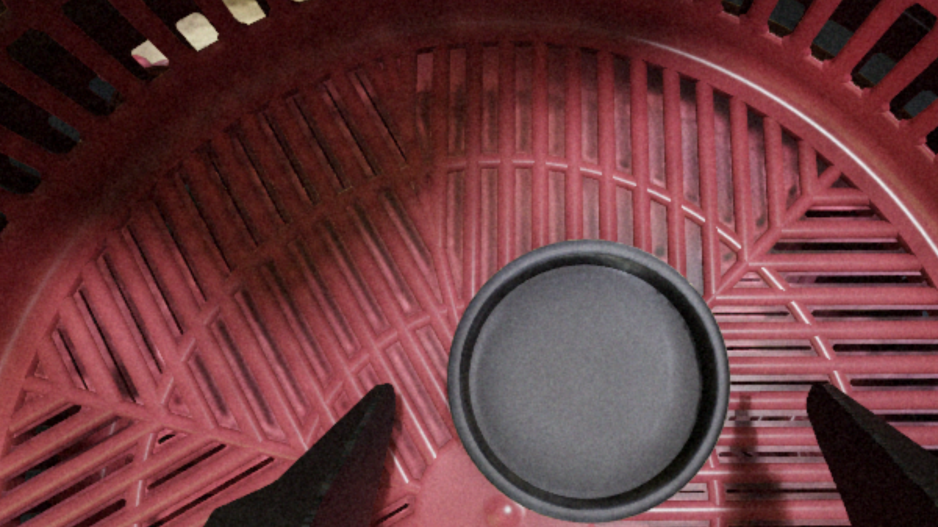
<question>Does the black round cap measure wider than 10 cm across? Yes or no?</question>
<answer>no</answer>
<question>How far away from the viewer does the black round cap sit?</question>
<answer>About 11.4 cm.</answer>
